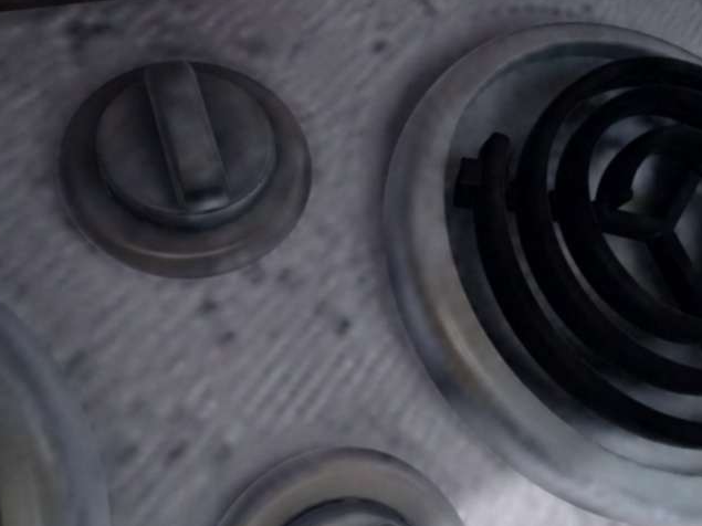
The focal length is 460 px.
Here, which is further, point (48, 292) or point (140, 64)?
point (140, 64)

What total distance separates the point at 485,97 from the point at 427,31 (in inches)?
1.16

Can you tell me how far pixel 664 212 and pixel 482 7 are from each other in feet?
0.267

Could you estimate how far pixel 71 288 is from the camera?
0.316 ft

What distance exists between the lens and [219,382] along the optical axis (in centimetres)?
9.5

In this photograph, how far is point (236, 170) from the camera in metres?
0.098

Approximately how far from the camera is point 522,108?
0.124 m

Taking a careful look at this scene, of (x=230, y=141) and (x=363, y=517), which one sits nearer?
(x=363, y=517)

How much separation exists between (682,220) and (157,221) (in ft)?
0.428

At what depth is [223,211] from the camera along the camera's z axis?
96mm

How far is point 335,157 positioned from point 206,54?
0.138 feet

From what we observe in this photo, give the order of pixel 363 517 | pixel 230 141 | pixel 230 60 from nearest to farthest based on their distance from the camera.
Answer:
pixel 363 517 < pixel 230 141 < pixel 230 60

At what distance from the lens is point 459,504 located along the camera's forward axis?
94 millimetres

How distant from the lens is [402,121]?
123 millimetres

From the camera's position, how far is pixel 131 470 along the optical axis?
8.7cm

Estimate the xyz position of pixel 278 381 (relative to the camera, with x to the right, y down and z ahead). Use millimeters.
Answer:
(-15, 25, 96)

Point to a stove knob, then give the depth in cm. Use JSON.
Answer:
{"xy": [203, 138], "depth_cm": 8.9}

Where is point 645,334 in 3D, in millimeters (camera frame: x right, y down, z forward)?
(70, 17, 107)
